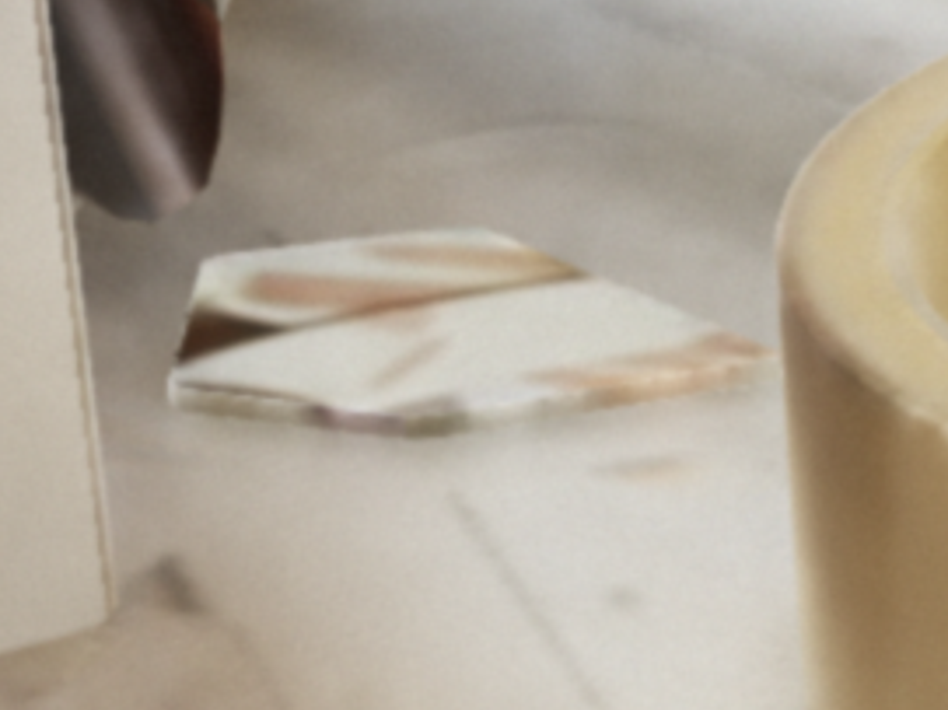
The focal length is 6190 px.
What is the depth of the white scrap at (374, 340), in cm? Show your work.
Physical span ≈ 4.2 cm
Edges: (172, 365), (671, 305)
Span in the image = √((671 - 172)² + (365 - 305)²) = 503 px
Distance from the camera = focal length · physical span / span in the image = 6190 · 4.2 / 503 = 51.7 cm
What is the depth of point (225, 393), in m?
0.507
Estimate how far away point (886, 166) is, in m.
0.453
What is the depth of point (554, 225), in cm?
54.2
